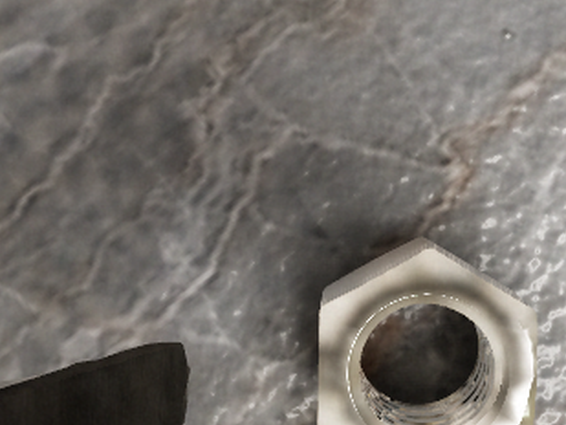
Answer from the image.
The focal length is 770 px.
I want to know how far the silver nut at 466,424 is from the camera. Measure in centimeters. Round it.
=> 8
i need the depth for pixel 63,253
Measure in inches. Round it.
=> 4
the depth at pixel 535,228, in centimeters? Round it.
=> 9
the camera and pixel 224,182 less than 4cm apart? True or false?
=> false
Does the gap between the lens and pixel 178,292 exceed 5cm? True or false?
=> true
